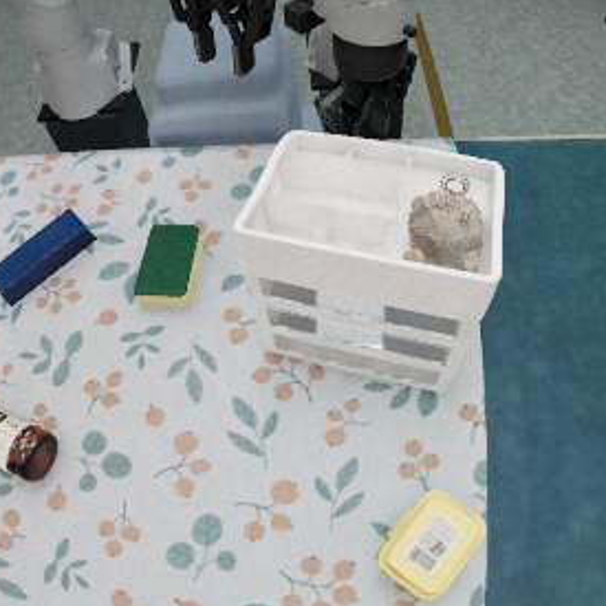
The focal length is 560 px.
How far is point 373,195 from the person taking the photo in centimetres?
51.3

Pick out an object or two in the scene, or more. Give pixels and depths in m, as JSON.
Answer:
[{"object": "tray insert", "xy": [351, 223], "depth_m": 0.483}, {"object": "blue box", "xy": [69, 228], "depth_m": 0.727}, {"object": "brown plush toy keychain", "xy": [441, 236], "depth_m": 0.453}]

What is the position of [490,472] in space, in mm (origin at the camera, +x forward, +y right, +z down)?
(579, 207, 188)

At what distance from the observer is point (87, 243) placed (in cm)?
74.8

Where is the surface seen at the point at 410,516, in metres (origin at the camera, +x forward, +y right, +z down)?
(0.500, 0.106, 0.200)

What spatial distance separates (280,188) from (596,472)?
470mm

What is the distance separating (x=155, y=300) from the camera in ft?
2.25

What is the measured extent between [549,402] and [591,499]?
12.4 cm

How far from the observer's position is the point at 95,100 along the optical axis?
0.88m

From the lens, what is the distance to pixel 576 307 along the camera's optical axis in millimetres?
660

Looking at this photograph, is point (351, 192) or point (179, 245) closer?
point (351, 192)

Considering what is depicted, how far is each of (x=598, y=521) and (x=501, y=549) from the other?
0.12 meters

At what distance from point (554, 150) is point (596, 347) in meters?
0.31

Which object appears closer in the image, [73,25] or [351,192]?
[351,192]

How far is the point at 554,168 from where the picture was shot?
2.506 feet

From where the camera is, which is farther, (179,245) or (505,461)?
(179,245)

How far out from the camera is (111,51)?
2.926 ft

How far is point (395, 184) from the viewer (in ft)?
1.61
